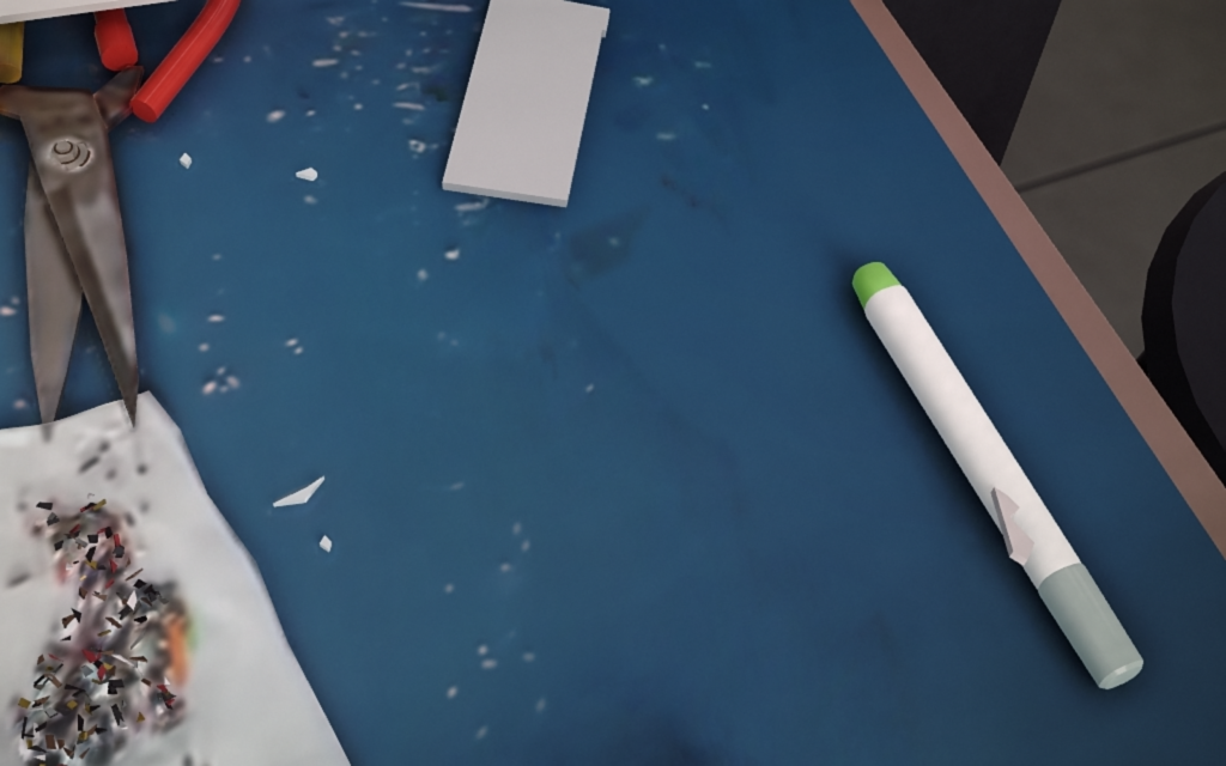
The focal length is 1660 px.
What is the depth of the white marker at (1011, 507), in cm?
41.5
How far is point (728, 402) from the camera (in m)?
0.417
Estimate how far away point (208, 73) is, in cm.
47.0
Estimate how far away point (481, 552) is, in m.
0.389
